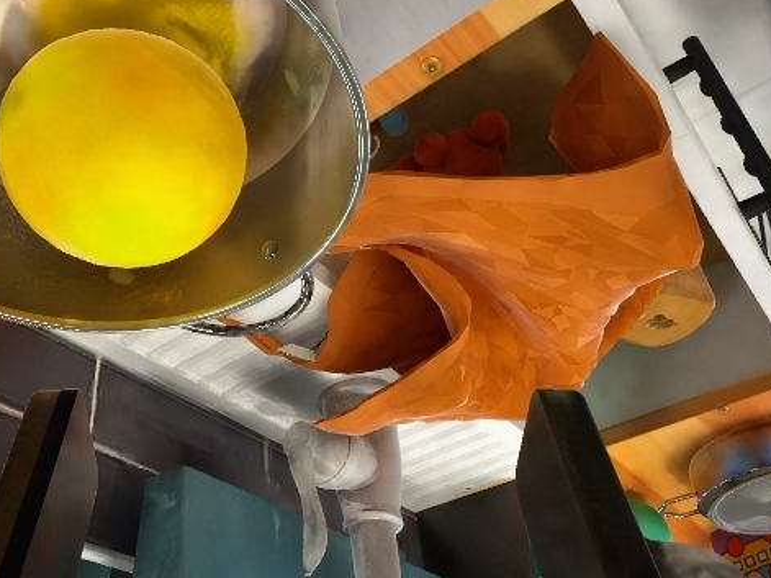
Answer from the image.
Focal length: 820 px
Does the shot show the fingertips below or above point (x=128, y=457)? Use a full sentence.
The fingertips appear above point (x=128, y=457) in the shot.
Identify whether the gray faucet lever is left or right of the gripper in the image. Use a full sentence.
Relative to my fingers, the gray faucet lever is on my right.
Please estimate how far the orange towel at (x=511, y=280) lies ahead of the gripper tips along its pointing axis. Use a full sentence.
The gripper's remaining advance to be level with the orange towel is 0.171 metres.
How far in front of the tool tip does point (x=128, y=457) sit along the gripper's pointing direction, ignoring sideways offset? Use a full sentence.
Along the gripper's pointing direction, point (x=128, y=457) lies ahead of the fingertips by 0.175 metres.
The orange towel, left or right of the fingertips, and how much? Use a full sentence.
Relative to the jaws, the side-to-side position of the orange towel is 0.086 metres to the right.
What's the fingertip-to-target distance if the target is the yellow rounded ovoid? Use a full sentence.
The distance separating the yellow rounded ovoid from the fingertips is 0.091 metres.
